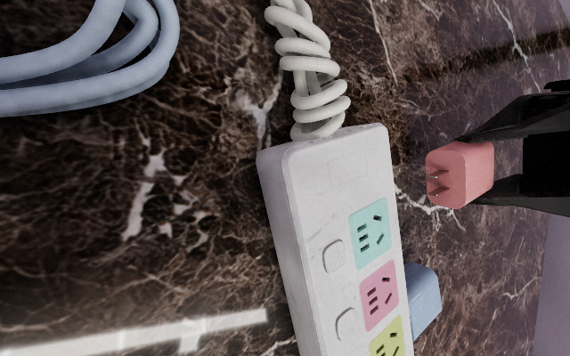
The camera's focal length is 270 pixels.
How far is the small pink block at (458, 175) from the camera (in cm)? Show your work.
True size ~ 4.9 cm
Edge pixels: (425, 175), (493, 175)
Apparent size = 493 - 425 = 68 px
Depth = focal length * true size / apparent size = 270 * 4.9 / 68 = 19.5 cm
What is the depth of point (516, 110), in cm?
20.8
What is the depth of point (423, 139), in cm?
23.9
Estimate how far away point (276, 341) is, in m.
0.16
